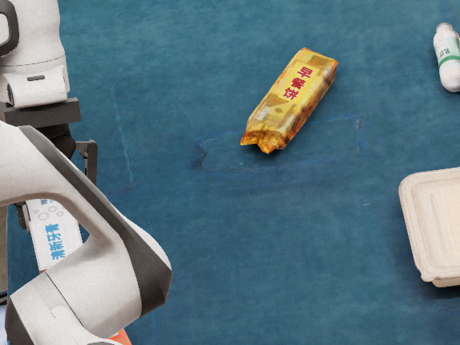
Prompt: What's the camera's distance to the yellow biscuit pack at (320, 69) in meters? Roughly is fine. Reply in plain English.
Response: From the viewpoint of this photo, the yellow biscuit pack at (320, 69) is 2.4 meters away.

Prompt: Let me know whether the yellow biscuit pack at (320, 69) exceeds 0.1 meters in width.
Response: No.

